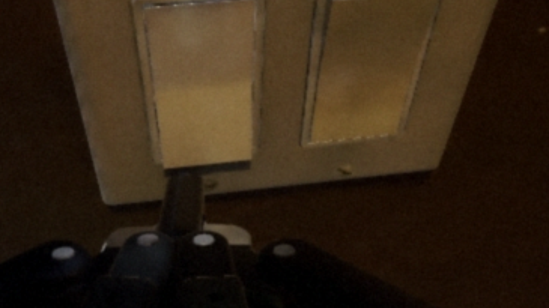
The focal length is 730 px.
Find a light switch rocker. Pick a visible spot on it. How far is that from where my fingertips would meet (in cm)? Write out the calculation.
Where the fingertips would meet: pixel (186, 207), depth ~ 21.2 cm
Light switch rocker: pixel (212, 36), depth ~ 18.5 cm
Ahead = object depth - fingertip depth = 18.5 - 21.2 = -2.7 cm
Right of the fingertips ~ 0.8 cm
Down from the fingertips ~ -4.6 cm
Distance = sqrt(ahead**2 + right**2 + down**2) = sqrt((-2.7)**2 + 0.8**2 + (-4.6)**2) = 5.4 cm
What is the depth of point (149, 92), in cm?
19.9
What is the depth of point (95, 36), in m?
0.183
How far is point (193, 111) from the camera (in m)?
0.205
